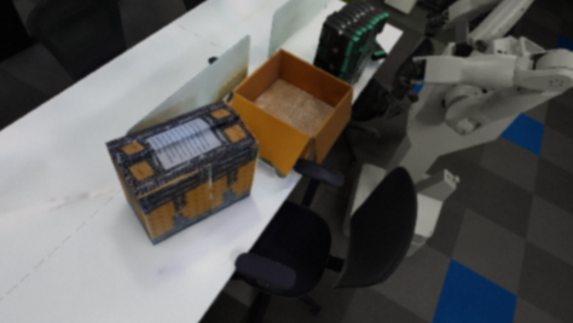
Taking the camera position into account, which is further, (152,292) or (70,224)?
(70,224)

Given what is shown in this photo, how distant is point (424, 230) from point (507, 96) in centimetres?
113.2

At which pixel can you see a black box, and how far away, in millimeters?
(331,59), 1993 millimeters

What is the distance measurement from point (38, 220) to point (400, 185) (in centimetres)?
145.2

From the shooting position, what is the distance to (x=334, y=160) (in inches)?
112.42

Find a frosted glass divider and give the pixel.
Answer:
(283, 24)

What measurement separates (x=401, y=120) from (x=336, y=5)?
111.7cm

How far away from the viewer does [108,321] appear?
1331 millimetres

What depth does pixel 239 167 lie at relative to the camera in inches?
57.73

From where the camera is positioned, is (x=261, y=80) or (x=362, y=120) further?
(x=362, y=120)

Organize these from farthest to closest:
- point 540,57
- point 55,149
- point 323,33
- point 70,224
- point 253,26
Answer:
point 253,26, point 323,33, point 55,149, point 70,224, point 540,57

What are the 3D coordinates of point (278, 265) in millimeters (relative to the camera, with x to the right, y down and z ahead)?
(-30, 419, 1487)

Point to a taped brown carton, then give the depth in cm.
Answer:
(195, 151), 134.8 cm

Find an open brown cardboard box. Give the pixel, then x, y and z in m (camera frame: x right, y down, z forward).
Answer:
[294, 71], at (0.048, -0.500, 2.108)

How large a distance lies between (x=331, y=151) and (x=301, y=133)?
3.994 ft

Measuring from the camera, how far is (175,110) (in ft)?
5.49

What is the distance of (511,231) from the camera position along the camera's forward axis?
271.1cm

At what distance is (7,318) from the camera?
1296mm

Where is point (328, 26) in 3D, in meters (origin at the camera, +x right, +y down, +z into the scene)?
(0.212, -0.675, 1.876)

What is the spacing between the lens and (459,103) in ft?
4.81

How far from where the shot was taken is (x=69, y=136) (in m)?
1.76

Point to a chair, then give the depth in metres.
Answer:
(380, 249), 1.456 metres
